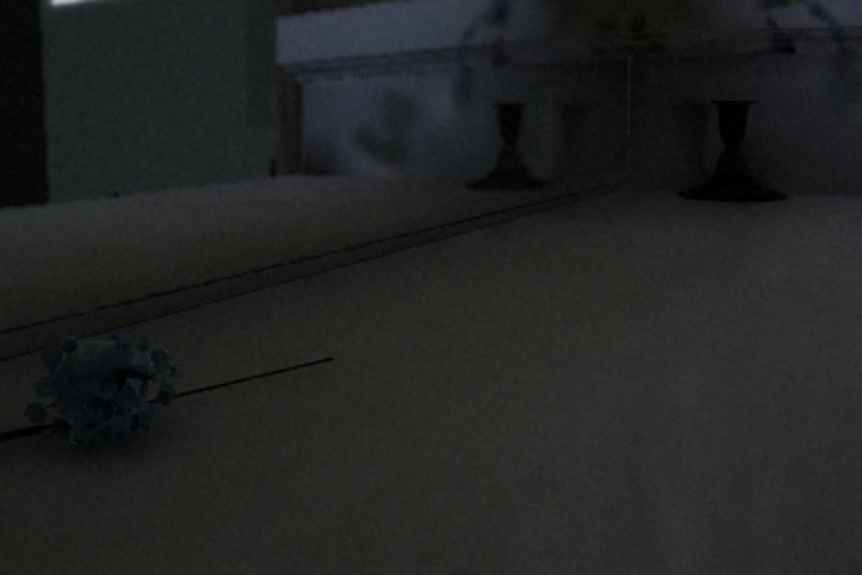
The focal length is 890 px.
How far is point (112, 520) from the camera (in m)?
0.192
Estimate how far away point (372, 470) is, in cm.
21.7
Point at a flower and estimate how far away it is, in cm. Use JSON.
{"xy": [88, 382], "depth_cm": 23.2}
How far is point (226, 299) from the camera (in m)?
0.413
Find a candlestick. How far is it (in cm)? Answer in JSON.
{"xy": [730, 159], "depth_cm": 80.7}
